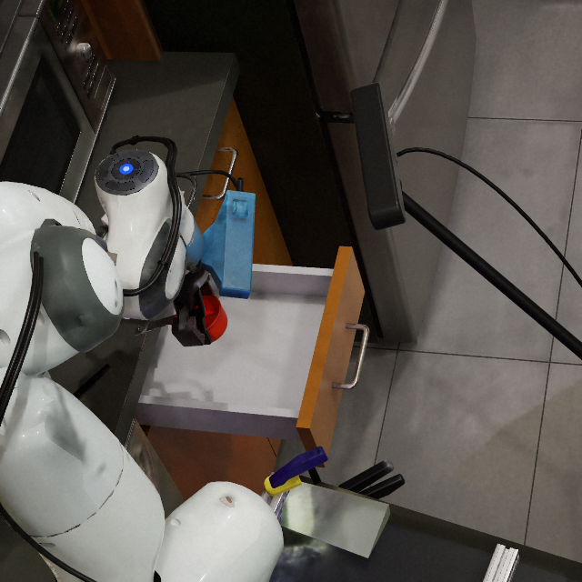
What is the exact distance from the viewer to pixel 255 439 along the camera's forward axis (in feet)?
8.195

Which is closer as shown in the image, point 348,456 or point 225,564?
point 225,564

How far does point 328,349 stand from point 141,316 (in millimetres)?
430

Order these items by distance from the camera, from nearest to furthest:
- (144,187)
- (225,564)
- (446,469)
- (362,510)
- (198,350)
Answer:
1. (225,564)
2. (144,187)
3. (362,510)
4. (198,350)
5. (446,469)

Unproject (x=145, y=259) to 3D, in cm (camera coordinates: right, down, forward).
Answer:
(-15.4, -3.3, 151.3)

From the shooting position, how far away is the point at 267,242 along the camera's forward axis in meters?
2.491

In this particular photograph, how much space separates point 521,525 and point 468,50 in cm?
107.5

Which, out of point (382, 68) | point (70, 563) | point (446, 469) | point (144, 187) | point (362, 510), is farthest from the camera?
point (446, 469)

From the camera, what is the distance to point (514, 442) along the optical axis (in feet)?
8.766

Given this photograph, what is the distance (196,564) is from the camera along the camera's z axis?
1.275 metres

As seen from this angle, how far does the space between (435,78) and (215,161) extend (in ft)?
2.164

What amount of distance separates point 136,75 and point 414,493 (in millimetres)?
965

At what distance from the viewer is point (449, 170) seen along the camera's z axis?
2.921m

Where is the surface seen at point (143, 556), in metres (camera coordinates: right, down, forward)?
(-0.124, 0.224, 1.199)

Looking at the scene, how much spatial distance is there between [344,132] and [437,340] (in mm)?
672

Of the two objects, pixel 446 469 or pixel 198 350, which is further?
pixel 446 469

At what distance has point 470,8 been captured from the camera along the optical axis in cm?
311.4

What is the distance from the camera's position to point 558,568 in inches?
64.21

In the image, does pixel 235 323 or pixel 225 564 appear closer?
pixel 225 564

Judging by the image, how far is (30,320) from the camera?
3.482ft

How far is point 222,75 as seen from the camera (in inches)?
85.12

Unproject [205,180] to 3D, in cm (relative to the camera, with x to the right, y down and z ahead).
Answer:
(-12.6, -16.3, 210.1)

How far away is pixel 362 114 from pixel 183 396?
711 mm
